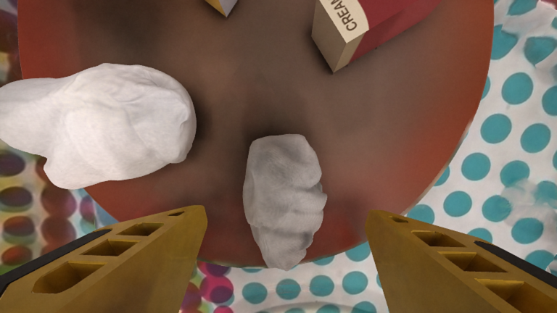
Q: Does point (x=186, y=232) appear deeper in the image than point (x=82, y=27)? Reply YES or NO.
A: NO
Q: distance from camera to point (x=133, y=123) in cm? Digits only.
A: 8.6
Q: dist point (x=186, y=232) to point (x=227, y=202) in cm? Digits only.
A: 5.3
